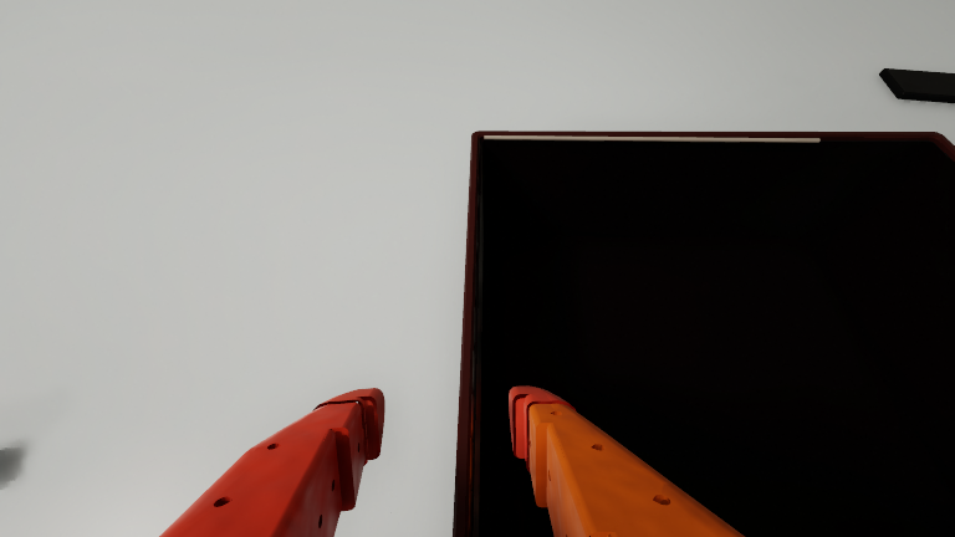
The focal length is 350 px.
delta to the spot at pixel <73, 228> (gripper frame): left: 166 millimeters, up: 32 millimeters, forward: 84 millimeters
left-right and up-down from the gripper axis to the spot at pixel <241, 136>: left: 115 millimeters, up: 78 millimeters
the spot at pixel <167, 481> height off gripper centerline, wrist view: down: 37 millimeters
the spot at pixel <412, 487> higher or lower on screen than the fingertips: lower
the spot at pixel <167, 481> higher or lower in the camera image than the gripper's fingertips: lower
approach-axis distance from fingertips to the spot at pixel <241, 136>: 123 millimeters
